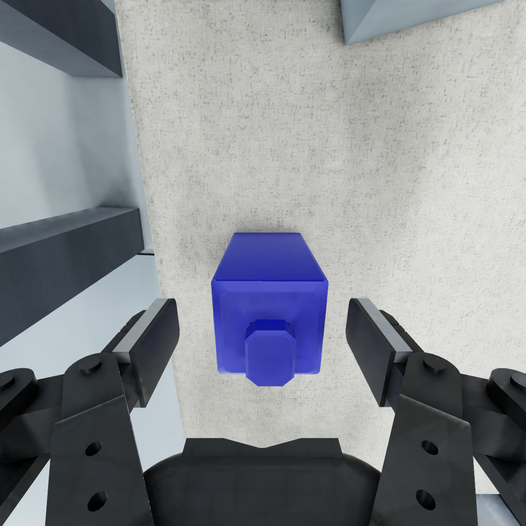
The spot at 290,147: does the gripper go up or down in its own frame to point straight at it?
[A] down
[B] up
B
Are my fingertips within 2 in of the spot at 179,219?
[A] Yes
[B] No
B
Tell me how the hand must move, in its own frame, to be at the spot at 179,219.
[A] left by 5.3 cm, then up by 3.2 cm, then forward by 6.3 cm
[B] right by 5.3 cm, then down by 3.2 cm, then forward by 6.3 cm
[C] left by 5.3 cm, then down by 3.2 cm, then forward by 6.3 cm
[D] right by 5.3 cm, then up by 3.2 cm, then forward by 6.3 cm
A
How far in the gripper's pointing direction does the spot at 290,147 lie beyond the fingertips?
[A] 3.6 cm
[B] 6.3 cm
B
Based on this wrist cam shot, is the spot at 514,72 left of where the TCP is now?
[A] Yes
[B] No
B
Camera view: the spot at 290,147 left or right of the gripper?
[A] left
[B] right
B
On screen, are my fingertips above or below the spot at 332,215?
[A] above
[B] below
B
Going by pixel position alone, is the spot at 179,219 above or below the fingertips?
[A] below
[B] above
B
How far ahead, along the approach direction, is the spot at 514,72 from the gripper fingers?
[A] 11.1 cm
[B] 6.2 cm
B
